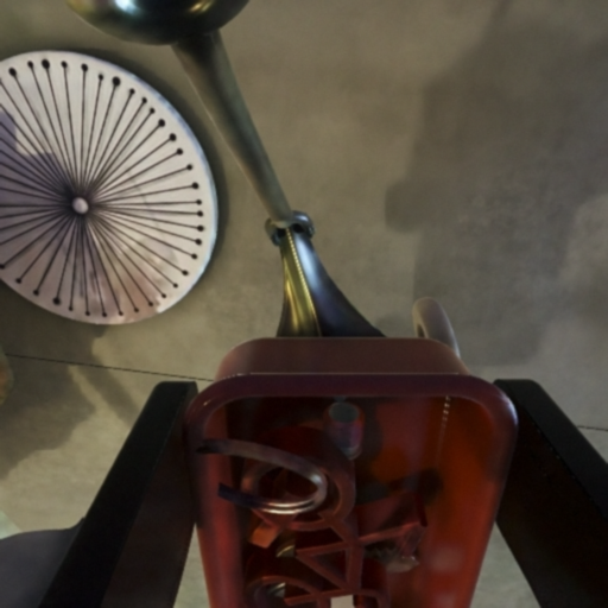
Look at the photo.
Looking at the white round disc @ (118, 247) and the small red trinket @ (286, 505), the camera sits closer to the small red trinket.
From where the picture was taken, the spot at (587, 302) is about seven inches away.
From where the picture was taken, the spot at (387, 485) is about three inches away.
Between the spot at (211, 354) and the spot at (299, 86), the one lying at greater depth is the spot at (211, 354).
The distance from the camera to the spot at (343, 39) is six inches.
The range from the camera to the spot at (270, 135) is six inches.
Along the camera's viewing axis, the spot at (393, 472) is three inches out.
